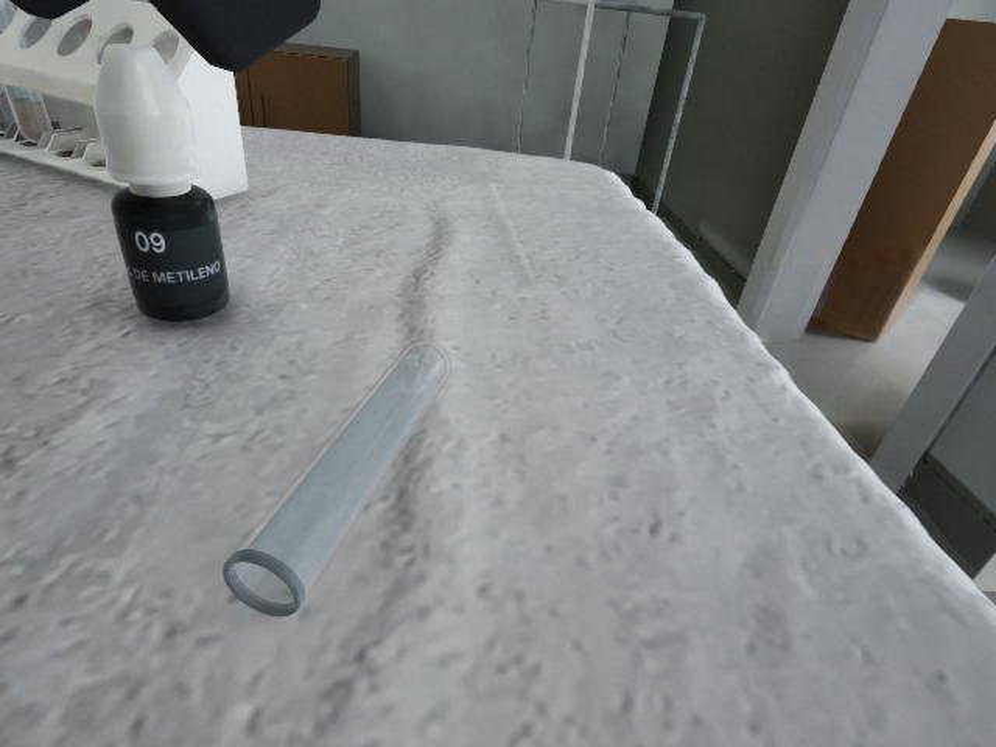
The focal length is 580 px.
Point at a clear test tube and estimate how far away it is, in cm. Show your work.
Position in the image: (361, 466)
Edge pixels: (316, 452), (370, 497)
Size in the image = √((370 − 316)² + (497 − 452)²) = 70 px
Real size ≈ 1.2 cm
Distance from the camera = focal length × real size ÷ size in the image = 580 × 1.2 ÷ 70 = 9.9 cm
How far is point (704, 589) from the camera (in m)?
0.095
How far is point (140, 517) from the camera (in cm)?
9.5
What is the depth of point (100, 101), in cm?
11.9
